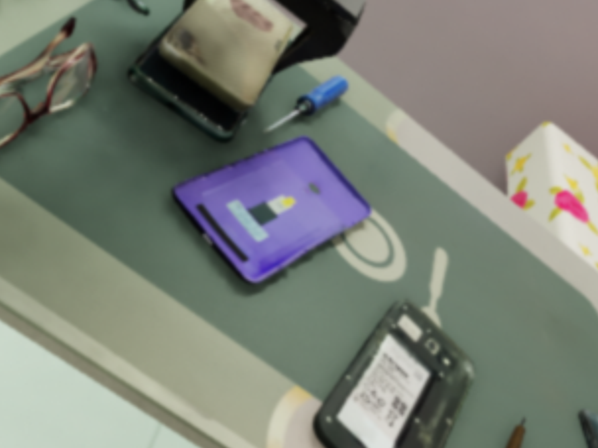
How much further from the camera does the blue handled screwdriver at 333,89 appear to be than the purple phone back cover at 282,217 (centimetres)? About 11.6 centimetres
How much further from the camera does the spot at 142,28 appear to be than the opened phone at 378,443 (centimetres)? About 12.1 centimetres
How much further from the camera does the spot at 559,323 appear to be than the spot at 79,152 (centimetres)? About 19.2 centimetres
Relative to the camera, is the spot at 364,272 farther off than the spot at 54,266? Yes
please estimate depth for the spot at 288,278
(Unit: centimetres) About 44.9 centimetres
